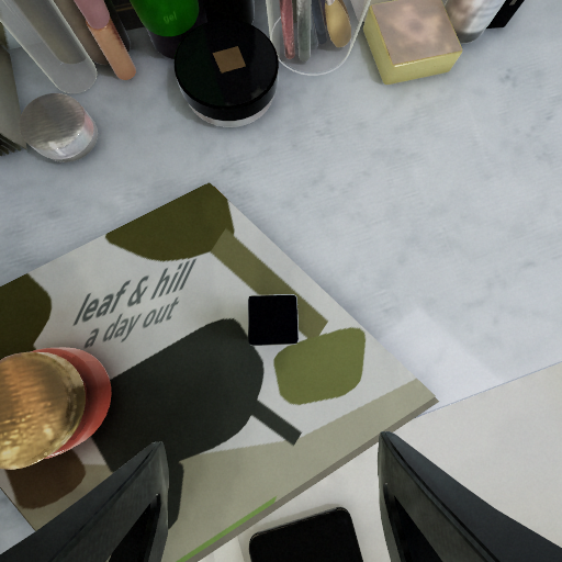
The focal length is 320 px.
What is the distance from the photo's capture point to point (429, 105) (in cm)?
26.8

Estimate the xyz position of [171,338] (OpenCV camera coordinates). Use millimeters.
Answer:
(-69, 37, 201)

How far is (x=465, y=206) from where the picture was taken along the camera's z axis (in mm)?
252

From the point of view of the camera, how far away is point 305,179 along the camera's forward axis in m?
0.252

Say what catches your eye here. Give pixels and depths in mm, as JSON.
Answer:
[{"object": "round black-lidded container", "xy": [215, 70], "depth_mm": 238}, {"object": "translucent container", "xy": [71, 60], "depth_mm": 235}, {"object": "small square box", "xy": [431, 41], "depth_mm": 255}, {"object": "pink tube", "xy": [109, 43], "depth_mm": 230}]

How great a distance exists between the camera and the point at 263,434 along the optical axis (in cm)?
19.2

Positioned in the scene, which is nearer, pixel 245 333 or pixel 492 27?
pixel 245 333

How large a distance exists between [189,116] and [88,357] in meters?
0.198

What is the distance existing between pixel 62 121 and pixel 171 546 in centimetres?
29.1

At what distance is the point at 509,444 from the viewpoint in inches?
14.00

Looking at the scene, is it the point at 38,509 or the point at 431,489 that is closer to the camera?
the point at 431,489

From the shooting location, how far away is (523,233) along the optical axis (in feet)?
0.819

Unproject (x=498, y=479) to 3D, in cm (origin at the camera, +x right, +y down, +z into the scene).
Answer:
(24.1, 21.9, 34.9)

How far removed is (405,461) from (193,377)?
151mm

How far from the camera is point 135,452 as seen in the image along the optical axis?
0.617 ft

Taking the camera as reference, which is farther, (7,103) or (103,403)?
(7,103)

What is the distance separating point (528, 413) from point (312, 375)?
1.063 feet

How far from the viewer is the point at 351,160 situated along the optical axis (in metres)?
0.257
